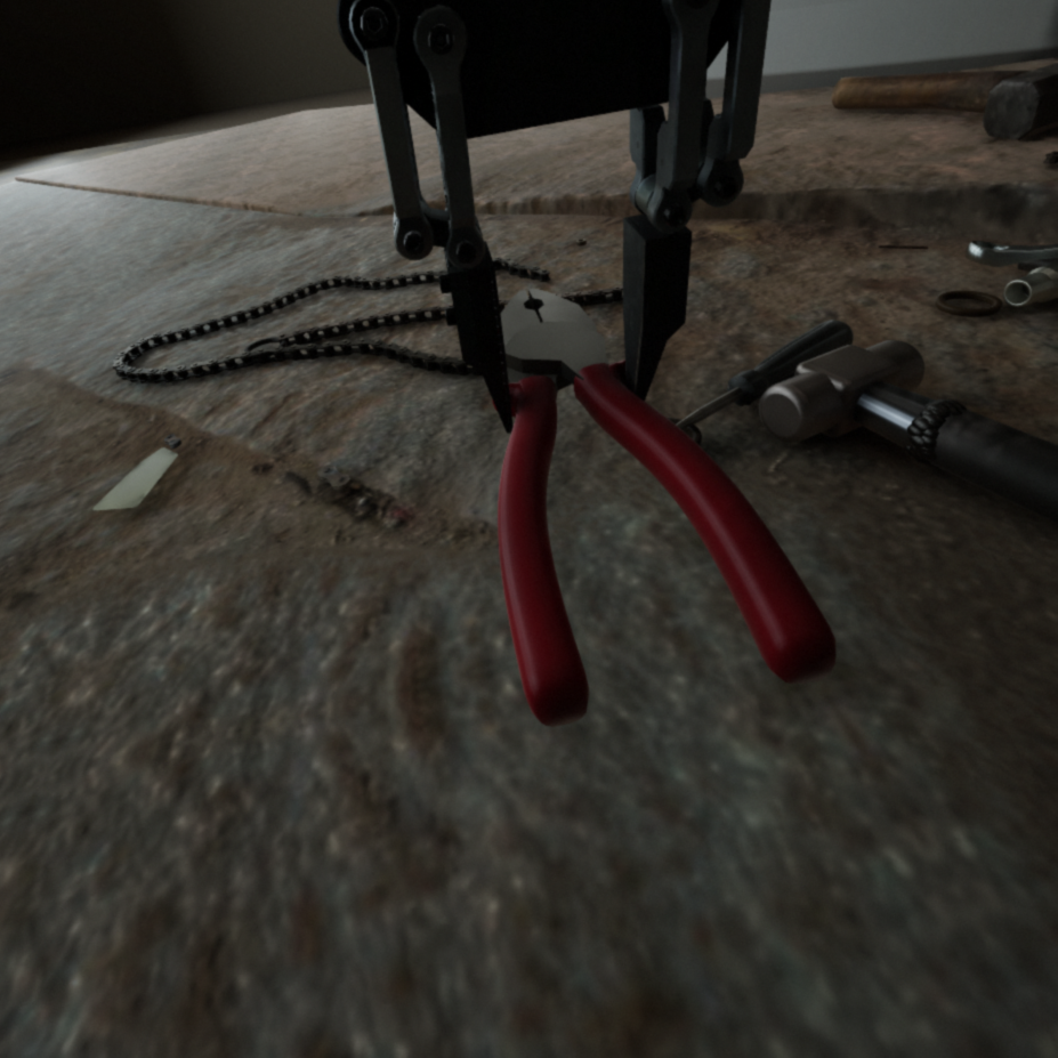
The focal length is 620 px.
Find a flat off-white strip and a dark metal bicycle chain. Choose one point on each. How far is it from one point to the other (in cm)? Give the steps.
Flat off-white strip: at (132, 490), depth: about 34.7 cm
Dark metal bicycle chain: at (144, 378), depth: about 46.6 cm
Gap in the image plane: about 9.8 cm
Depth gap = 46.6 - 34.7 = 11.9 cm
Distance = sqrt(gap in the image plane^2 + depth gap^2) = sqrt(9.8^2 + 11.9^2) = 15.4 cm
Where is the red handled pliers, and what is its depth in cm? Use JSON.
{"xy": [743, 559], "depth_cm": 13.4}
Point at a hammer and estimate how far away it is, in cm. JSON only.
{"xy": [875, 373], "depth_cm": 28.3}
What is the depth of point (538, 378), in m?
0.206
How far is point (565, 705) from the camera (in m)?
0.120
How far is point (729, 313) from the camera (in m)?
0.425
